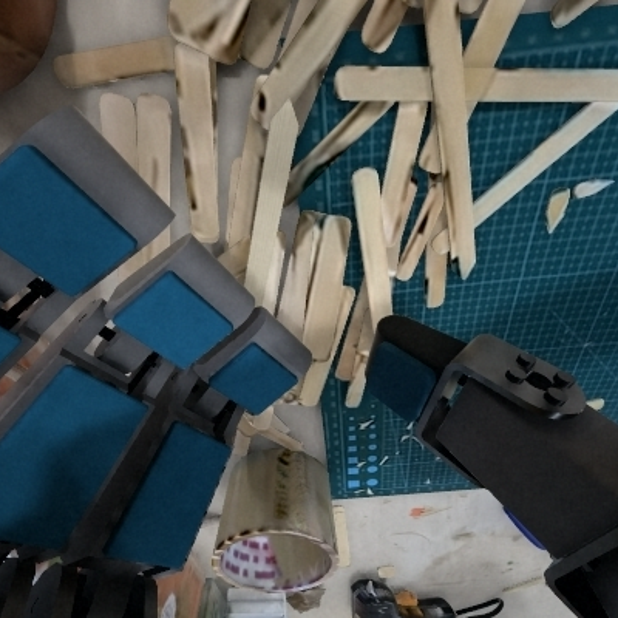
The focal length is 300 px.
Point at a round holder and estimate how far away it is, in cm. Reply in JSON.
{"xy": [286, 549], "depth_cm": 23.7}
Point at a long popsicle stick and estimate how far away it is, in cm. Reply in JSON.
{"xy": [264, 230], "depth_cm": 14.2}
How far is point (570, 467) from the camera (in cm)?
6.1
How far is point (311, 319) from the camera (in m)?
0.168
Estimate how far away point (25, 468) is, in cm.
5.9
